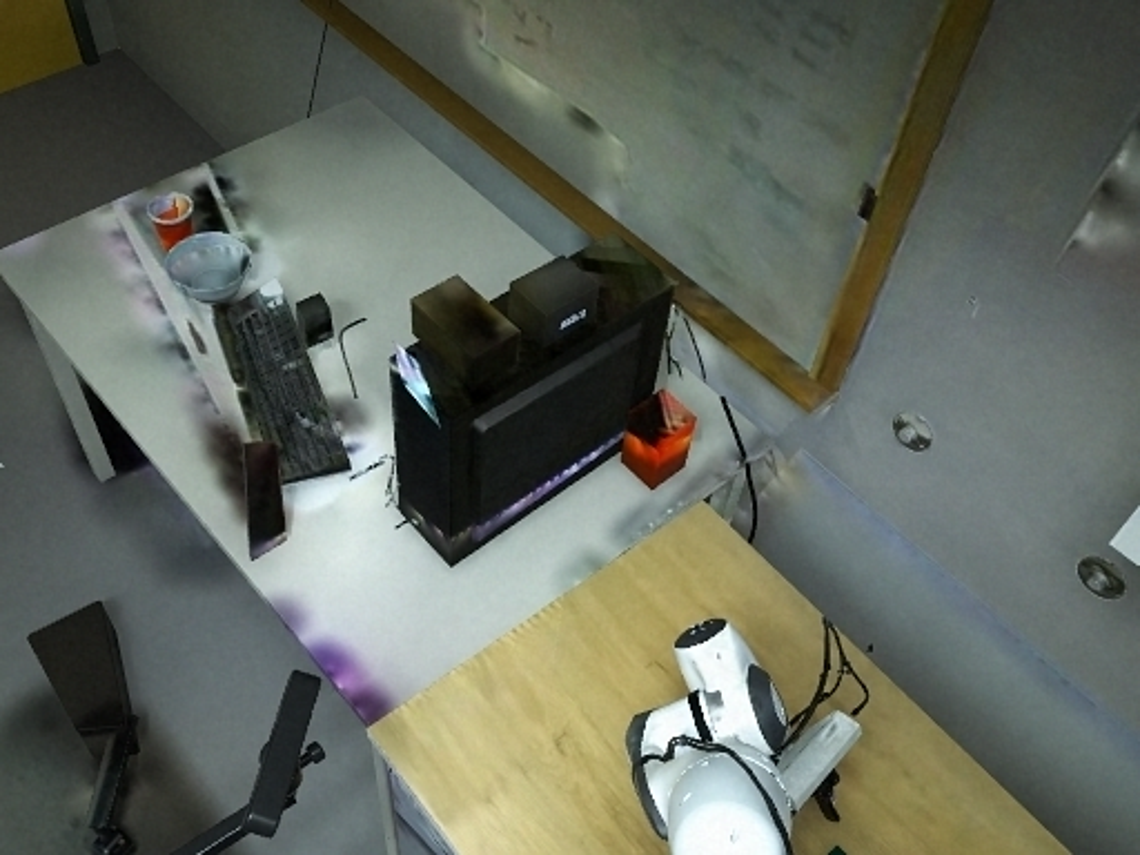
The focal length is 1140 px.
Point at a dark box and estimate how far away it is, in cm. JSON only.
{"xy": [448, 326], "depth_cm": 162.5}
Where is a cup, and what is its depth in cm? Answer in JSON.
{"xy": [168, 217], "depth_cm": 228.9}
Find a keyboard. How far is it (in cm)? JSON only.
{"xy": [272, 346], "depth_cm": 216.7}
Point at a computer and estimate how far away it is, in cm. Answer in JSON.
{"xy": [544, 399], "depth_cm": 174.3}
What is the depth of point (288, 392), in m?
2.103
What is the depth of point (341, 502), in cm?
200.0
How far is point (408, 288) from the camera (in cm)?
233.2
